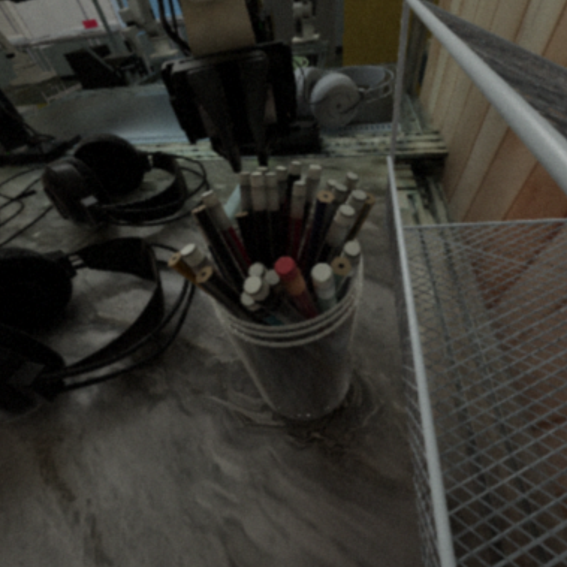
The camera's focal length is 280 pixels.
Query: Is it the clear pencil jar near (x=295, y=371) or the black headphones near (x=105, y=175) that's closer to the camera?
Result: The clear pencil jar
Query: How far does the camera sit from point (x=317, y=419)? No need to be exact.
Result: 24 centimetres
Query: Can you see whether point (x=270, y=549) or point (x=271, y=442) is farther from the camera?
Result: Point (x=271, y=442)
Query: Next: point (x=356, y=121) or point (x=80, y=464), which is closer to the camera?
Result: Point (x=80, y=464)
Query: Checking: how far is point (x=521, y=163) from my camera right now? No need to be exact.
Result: 26 centimetres
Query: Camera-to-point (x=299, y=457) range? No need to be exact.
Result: 23 centimetres
